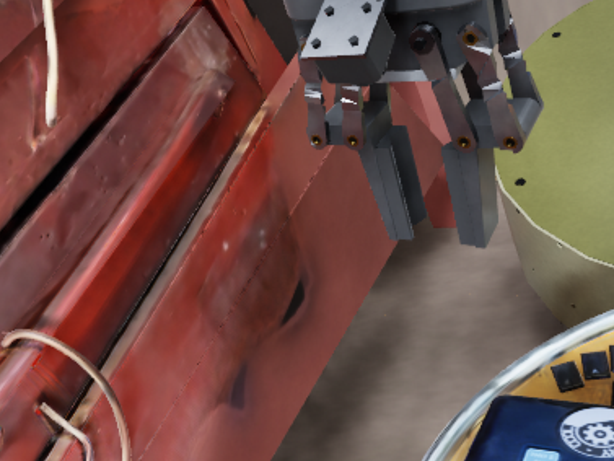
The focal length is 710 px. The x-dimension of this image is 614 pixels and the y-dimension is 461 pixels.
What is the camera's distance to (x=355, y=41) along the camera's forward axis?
0.812 ft

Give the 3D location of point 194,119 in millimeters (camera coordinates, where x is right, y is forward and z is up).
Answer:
(-91, 573, 90)

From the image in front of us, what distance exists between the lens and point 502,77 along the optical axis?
1.54 m

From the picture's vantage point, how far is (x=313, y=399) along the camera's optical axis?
1.13m

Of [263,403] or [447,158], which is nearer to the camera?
[447,158]

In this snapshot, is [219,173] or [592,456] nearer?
[592,456]

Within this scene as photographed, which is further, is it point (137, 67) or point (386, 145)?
point (137, 67)

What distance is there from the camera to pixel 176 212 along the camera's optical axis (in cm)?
58.3

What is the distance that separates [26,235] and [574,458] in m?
0.35

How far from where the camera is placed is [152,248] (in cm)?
56.0

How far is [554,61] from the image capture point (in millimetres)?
919

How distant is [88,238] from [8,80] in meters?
0.12

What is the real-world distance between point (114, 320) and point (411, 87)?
0.68 meters

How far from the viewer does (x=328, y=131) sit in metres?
0.33

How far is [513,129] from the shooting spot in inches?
11.00

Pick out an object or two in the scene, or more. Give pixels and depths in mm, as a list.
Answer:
- power cord (7,342): 441 mm

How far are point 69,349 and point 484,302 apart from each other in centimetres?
81.5

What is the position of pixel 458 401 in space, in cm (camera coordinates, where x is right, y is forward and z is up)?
(21.9, 102.7, -24.6)
